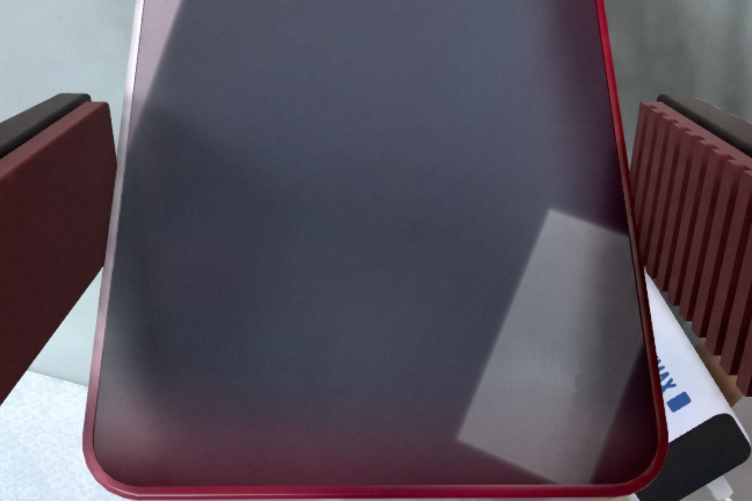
camera view, up or down, to get the fingers pointed at the white charging cable near <721, 483>
Use a full sentence.
In my own camera frame, to point at the white charging cable near <721, 483> I have to go down.
Please report the left/right offset of the white charging cable near <721, 483> from the gripper. (in mm) Use a full sentence.
The lateral shift required before the jaws line up with the white charging cable near <721, 483> is 189 mm to the right.
How far does the TCP still need to travel forward to reach the level of the white charging cable near <721, 483>? (in mm) Use a full sentence.
The gripper's remaining advance to be level with the white charging cable near <721, 483> is 202 mm.
